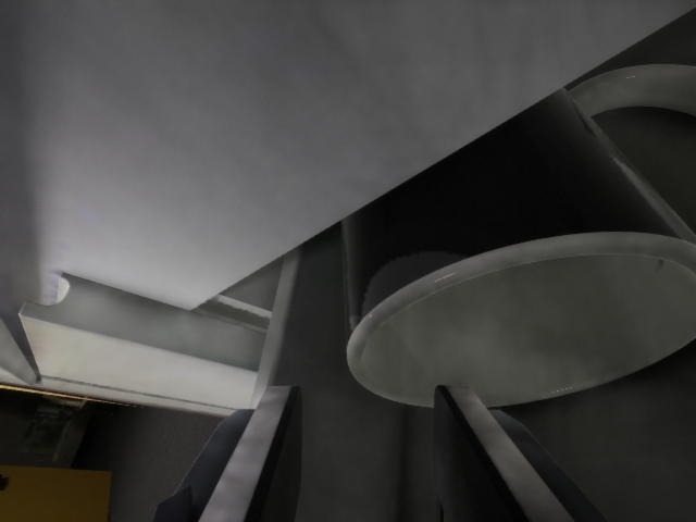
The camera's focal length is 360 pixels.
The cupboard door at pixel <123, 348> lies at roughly 15.0 centimetres from the camera.
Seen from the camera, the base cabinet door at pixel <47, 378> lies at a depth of 45.4 centimetres.
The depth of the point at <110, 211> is 8.3 centimetres.
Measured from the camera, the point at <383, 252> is 7.4 centimetres away.
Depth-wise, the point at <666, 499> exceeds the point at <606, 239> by 3.1 centimetres.
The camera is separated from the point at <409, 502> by 13.7 centimetres.
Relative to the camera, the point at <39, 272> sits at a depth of 13.1 centimetres.
